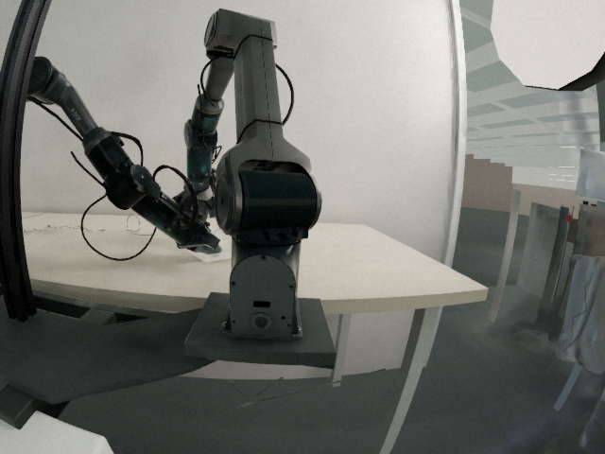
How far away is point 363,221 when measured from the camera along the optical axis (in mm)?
1139

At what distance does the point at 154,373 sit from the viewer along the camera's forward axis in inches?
7.88

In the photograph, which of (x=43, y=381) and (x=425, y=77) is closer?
(x=43, y=381)

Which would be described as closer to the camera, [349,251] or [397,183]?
[349,251]

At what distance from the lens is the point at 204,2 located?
2.841 ft

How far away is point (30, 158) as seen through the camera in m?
0.84

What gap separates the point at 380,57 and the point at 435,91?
0.961ft

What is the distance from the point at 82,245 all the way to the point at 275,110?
0.58 meters

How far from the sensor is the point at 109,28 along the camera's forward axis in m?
0.81

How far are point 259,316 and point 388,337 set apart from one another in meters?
1.20

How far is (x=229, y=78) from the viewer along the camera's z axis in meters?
0.44

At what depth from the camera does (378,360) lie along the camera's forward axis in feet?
4.23

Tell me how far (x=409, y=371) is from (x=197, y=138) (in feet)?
2.30

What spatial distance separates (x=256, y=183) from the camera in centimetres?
25.0

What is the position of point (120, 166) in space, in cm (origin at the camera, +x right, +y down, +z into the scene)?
(-27.7, -9.1, 37.0)

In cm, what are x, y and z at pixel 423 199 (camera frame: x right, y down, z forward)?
(52.2, -12.1, 116.6)

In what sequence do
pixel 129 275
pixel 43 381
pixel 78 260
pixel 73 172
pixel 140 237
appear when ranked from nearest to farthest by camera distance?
pixel 43 381, pixel 129 275, pixel 78 260, pixel 140 237, pixel 73 172

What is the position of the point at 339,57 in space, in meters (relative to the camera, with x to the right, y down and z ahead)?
(0.149, -0.676, 1.000)

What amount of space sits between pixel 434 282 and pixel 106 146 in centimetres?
60.7

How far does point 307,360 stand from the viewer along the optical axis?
0.24 m

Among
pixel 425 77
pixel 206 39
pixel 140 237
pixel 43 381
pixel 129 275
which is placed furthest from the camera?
pixel 425 77

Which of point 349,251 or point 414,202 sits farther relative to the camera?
point 414,202

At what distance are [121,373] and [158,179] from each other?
3.054 feet
